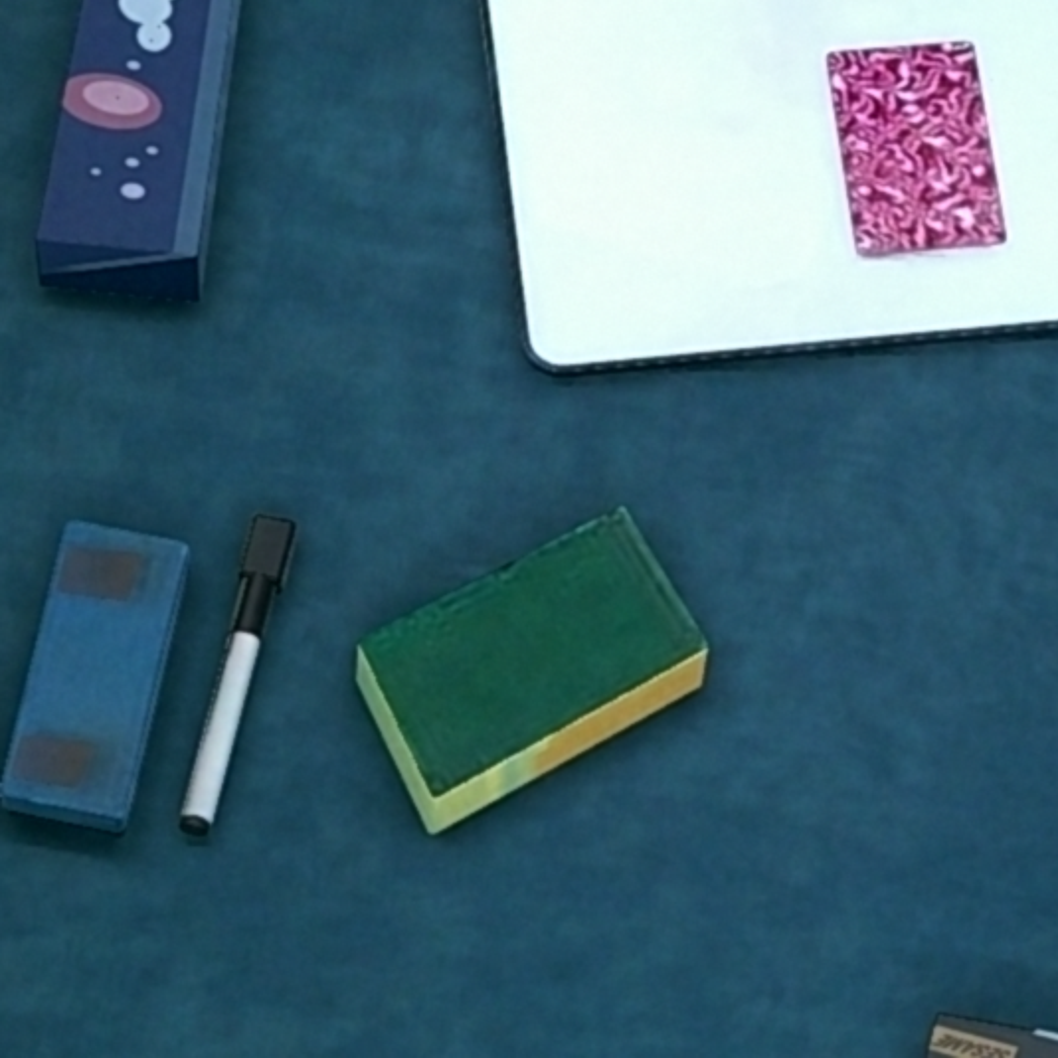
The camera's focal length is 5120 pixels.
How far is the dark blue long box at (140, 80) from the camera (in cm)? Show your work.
Physical size: about 6.0 cm
Edges: (67, 70), (229, 92)
Apparent size = sqrt((229 - 67)^2 + (92 - 70)^2) = 163 px
Depth = focal length * physical size / apparent size = 5120 * 6.0 / 163 = 188.5 cm
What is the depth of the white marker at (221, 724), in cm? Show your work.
Physical size: about 7.5 cm
Edges: (191, 836), (246, 633)
Apparent size = sqrt((246 - 191)^2 + (836 - 633)^2) = 210 px
Depth = focal length * physical size / apparent size = 5120 * 7.5 / 210 = 182.9 cm
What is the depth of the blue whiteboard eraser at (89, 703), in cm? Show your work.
Physical size: about 10.7 cm
Edges: (59, 826), (132, 532)
Apparent size = sqrt((132 - 59)^2 + (826 - 532)^2) = 303 px
Depth = focal length * physical size / apparent size = 5120 * 10.7 / 303 = 180.8 cm
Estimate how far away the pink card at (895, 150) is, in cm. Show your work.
Physical size: about 5.7 cm
Edges: (840, 159), (990, 136)
Apparent size = sqrt((990 - 840)^2 + (159 - 136)^2) = 152 px
Depth = focal length * physical size / apparent size = 5120 * 5.7 / 152 = 192.0 cm
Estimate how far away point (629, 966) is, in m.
1.75
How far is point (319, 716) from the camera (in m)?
1.78
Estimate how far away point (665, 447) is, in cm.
184.6
